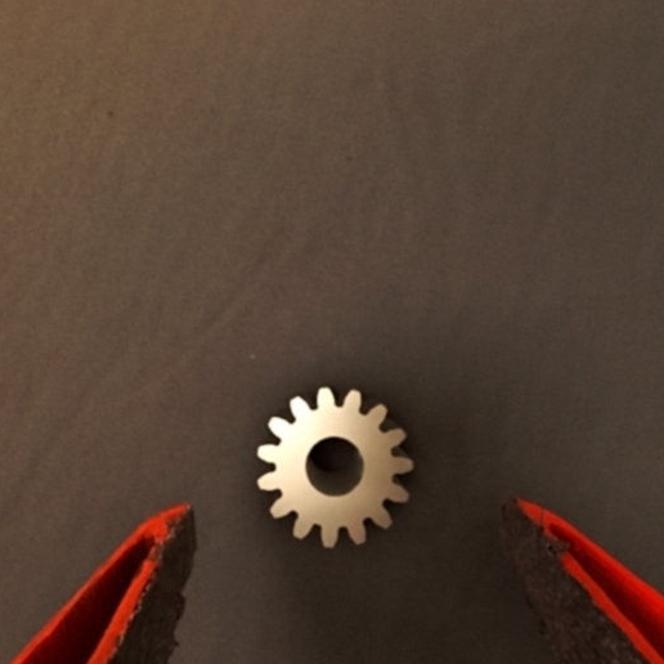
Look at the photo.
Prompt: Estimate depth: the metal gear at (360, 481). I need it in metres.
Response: Somewhere near 0.116 m.

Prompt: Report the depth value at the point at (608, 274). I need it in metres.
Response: It's 0.150 m away.

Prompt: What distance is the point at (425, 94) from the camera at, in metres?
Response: Approximately 0.153 m.

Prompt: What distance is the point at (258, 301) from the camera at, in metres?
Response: The depth is 0.145 m.

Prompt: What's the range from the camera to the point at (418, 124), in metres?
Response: Maybe 0.152 m.

